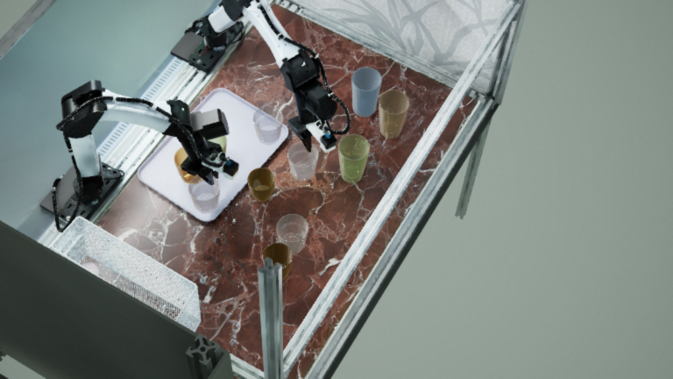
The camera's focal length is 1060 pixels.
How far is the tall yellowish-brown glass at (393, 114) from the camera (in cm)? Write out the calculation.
Actual span: about 7.3 cm
Edges: (379, 114), (406, 114)
Span in the image = 406 - 379 = 27 px
Depth = focal length * actual span / span in the image = 1060 * 7.3 / 27 = 286.6 cm
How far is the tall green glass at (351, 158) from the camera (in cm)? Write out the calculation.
Actual span: about 7.4 cm
Edges: (339, 158), (367, 158)
Span in the image = 367 - 339 = 28 px
Depth = focal length * actual span / span in the image = 1060 * 7.4 / 28 = 280.1 cm
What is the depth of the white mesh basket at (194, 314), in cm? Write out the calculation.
Actual span: about 35.9 cm
Edges: (63, 231), (199, 310)
Span in the image = sqrt((199 - 63)^2 + (310 - 231)^2) = 157 px
Depth = focal length * actual span / span in the image = 1060 * 35.9 / 157 = 242.4 cm
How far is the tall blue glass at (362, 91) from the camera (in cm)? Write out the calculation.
Actual span: about 7.6 cm
Edges: (352, 91), (379, 91)
Span in the image = 379 - 352 = 27 px
Depth = focal length * actual span / span in the image = 1060 * 7.6 / 27 = 298.4 cm
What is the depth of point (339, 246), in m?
2.81
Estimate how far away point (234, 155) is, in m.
2.94
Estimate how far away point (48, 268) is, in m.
1.85
